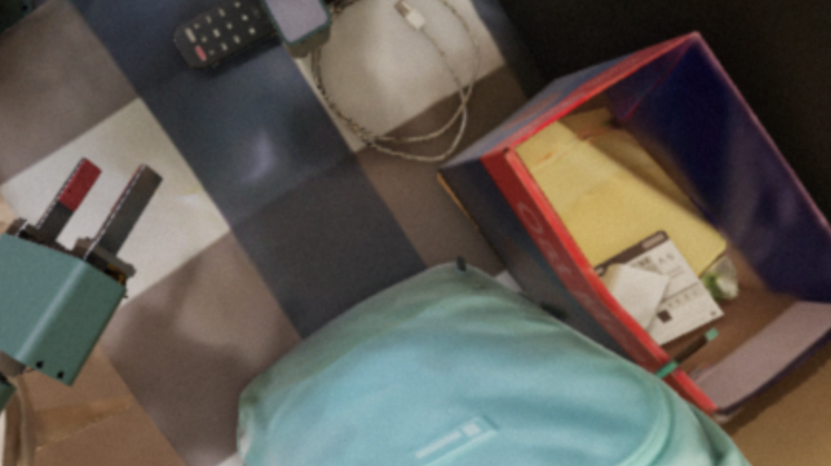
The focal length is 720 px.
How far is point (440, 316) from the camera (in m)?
0.623
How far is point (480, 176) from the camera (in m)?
0.650
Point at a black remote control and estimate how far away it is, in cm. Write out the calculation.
Position in the image: (216, 39)
Edge pixels: (208, 7), (234, 55)
Span in the image = √((234 − 208)² + (55 − 7)²) = 55 px
Real span ≈ 5.4 cm
Distance = focal length × real span ÷ span in the image = 720 × 5.4 ÷ 55 = 70.7 cm
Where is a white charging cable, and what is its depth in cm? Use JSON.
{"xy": [411, 18], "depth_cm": 76.9}
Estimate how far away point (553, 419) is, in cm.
43.7
